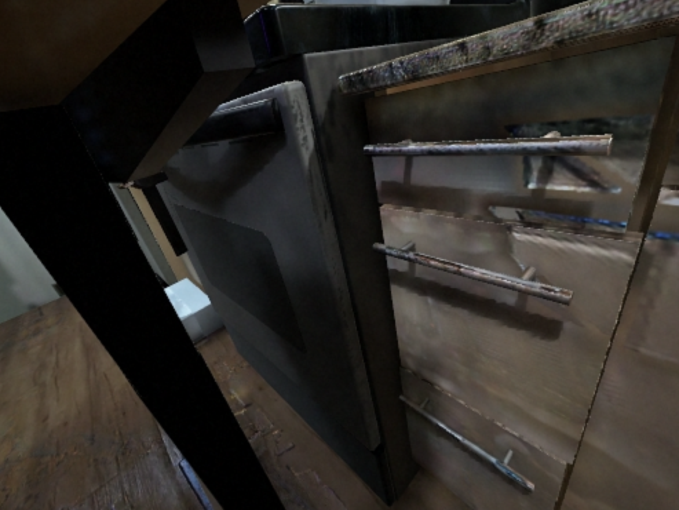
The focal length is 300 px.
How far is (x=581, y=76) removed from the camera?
0.659 ft

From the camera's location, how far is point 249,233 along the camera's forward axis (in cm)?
49.7

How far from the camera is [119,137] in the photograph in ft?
0.54

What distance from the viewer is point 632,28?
0.15m

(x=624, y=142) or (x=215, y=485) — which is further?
(x=215, y=485)

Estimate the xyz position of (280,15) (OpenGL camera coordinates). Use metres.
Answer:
(-0.052, 0.207, -0.259)

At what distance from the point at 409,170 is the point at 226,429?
0.33 m

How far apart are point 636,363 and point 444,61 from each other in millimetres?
296

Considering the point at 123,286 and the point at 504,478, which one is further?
the point at 504,478

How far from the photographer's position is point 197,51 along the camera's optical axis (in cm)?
9.1

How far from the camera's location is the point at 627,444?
0.29 metres

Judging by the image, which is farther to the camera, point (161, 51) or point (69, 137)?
point (69, 137)

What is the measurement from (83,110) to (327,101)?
206 mm

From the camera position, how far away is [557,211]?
246 mm

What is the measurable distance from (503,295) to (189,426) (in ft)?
1.07

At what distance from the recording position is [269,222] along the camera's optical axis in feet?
1.40

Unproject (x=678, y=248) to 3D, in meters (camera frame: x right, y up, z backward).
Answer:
(0.231, 0.004, -0.207)
